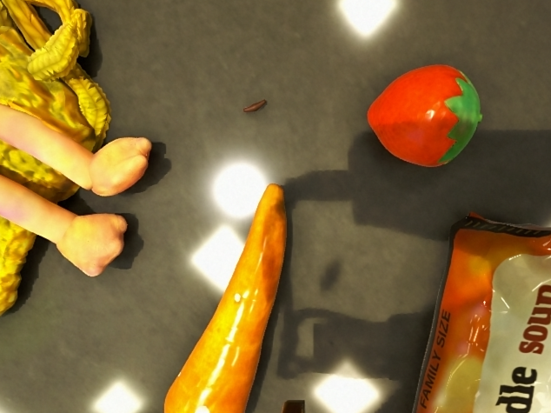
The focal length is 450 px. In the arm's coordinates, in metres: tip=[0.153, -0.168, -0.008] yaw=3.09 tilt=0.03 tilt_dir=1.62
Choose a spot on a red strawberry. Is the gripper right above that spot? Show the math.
Red strawberry: at (433, 99)
Spot straight below the gripper: (386, 332)
Gap right in the picture ≈ 0.012 m
Gap up in the picture ≈ 0.116 m
Picture right, in the arm's axes = (cos(yaw), sin(yaw)) = (cos(3.09), sin(3.09)) = (-0.999, 0.052)
Picture up, in the arm's axes = (-sin(yaw), cos(yaw)) = (-0.052, -0.999)
Move = gap right × picture right + gap up × picture up = 0.012 × (-0.999, 0.052) + 0.116 × (-0.052, -0.999) = (-0.018, -0.115) m
Target = tip + move = (0.153, -0.168) + (-0.018, -0.115) = (0.135, -0.283) m
Length of the move = √((-0.018)² + (-0.115)²) = 0.116 m
Lined up (within 0.02 m)? 0.116 ≥ 0.02, so no
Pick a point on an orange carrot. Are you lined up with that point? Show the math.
Orange carrot: at (207, 389)
Spot straight below the gripper: (386, 332)
Gap right in the picture ≈ -0.091 m
Gap up in the picture ≈ -0.017 m
Picture right, in the arm's axes = (cos(yaw), sin(yaw)) = (cos(3.09), sin(3.09)) = (-0.999, 0.052)
Picture up, in the arm's axes = (-sin(yaw), cos(yaw)) = (-0.052, -0.999)
Move = gap right × picture right + gap up × picture up = -0.091 × (-0.999, 0.052) + (-0.017) × (-0.052, -0.999) = (0.092, 0.012) m
Target = tip + move = (0.153, -0.168) + (0.092, 0.012) = (0.245, -0.156) m
Length of the move = √(0.092² + 0.012²) = 0.093 m
Lined up (within 0.02 m)? 0.093 ≥ 0.02, so no
